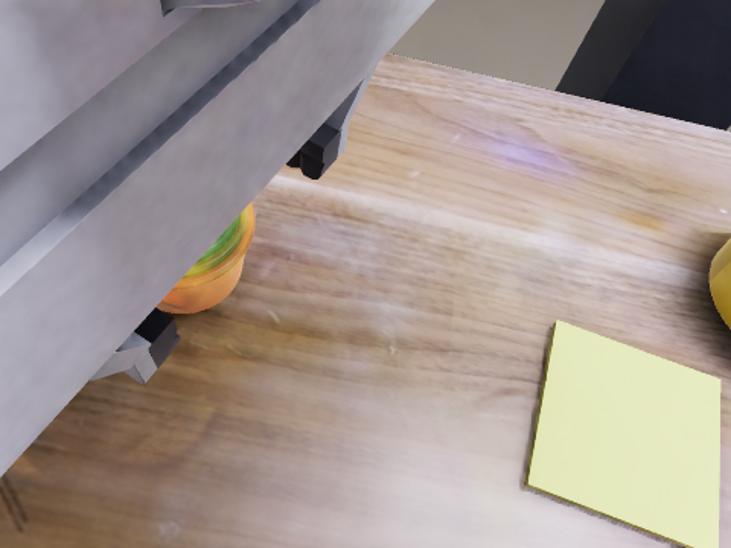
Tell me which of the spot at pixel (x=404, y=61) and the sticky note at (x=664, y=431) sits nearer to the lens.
The sticky note at (x=664, y=431).

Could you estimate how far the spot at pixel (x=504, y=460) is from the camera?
24.4 centimetres.

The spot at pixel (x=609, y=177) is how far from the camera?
33.2 centimetres.

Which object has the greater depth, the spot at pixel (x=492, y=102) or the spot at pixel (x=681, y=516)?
The spot at pixel (x=492, y=102).

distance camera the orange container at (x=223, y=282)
23.8 centimetres.

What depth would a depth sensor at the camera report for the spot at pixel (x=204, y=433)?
23.1 centimetres.

